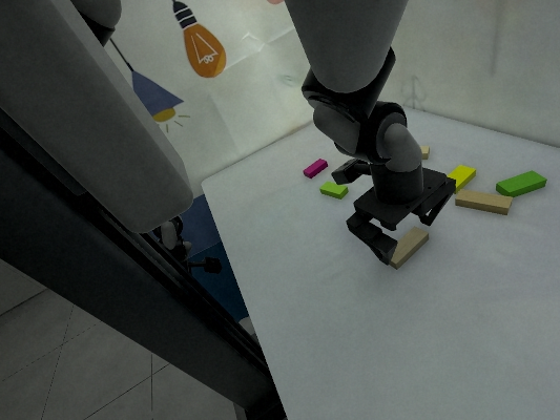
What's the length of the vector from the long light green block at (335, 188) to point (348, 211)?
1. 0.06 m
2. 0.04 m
1. 0.06 m

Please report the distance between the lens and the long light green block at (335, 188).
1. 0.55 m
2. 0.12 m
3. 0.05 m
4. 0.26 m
1. 0.55 m

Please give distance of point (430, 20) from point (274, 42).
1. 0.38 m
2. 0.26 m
1. 0.38 m

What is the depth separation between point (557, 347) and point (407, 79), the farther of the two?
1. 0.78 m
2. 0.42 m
2. 0.42 m

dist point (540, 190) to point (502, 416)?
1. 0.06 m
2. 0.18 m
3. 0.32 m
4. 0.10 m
3. 0.32 m

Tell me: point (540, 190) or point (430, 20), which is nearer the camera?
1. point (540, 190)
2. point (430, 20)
1. point (540, 190)

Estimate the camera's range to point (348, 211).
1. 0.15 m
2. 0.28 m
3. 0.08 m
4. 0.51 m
4. 0.51 m

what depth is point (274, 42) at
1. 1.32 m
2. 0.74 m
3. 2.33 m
2. 0.74 m

